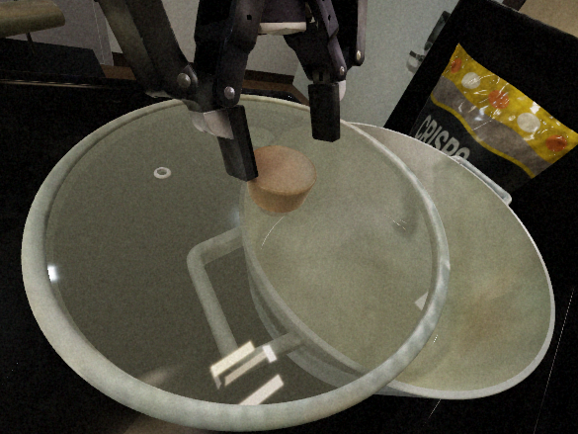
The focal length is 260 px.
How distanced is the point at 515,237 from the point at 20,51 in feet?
5.799

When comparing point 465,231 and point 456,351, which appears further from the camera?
point 465,231

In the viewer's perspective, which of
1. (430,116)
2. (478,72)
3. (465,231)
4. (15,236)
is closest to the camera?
(15,236)

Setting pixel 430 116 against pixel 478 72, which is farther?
pixel 430 116

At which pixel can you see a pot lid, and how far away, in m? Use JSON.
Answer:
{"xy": [171, 301], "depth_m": 0.122}

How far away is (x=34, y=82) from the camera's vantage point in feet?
1.164

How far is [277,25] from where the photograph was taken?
123 millimetres

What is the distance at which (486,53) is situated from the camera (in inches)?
15.08

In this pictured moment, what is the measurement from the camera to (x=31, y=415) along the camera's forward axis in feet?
0.552

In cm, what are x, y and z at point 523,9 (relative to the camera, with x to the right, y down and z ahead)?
(78.5, -69.1, 75.5)

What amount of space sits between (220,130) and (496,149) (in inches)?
15.65

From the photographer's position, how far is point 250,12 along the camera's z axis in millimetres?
106

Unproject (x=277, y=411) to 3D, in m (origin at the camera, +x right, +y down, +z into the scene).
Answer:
(-0.003, 0.073, 0.099)

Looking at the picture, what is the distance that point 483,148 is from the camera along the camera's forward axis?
1.127ft

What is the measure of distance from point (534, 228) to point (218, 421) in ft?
1.733

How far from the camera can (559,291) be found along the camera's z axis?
0.264 meters

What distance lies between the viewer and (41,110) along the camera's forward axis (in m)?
0.333

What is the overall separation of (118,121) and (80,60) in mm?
1500
